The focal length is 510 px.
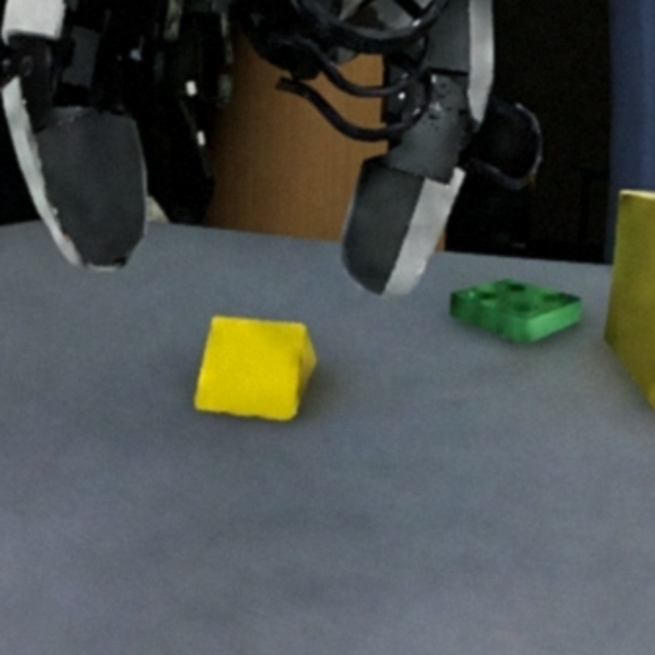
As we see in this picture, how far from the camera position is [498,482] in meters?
0.106

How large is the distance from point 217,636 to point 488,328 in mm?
156

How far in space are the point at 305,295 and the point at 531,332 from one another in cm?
10.7

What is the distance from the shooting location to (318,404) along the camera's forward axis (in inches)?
5.62

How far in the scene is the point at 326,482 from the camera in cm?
10.9

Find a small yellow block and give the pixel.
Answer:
(275, 379)

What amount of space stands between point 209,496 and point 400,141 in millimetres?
86

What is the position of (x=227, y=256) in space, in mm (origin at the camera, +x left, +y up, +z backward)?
(63, 43, -312)

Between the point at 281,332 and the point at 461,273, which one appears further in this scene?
the point at 461,273

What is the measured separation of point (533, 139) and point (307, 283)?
0.166 meters

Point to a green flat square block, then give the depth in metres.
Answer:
(472, 305), 0.198 metres

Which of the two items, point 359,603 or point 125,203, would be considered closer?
point 359,603

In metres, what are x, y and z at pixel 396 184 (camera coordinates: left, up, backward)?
(-0.014, 0.029, -0.099)

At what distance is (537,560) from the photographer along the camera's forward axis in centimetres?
8.2

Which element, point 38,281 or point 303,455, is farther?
point 38,281

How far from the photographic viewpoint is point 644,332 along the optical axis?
136mm

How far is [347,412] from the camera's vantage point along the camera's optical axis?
13.9 cm

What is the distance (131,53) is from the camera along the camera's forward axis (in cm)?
11.4

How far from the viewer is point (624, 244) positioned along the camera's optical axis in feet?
0.507
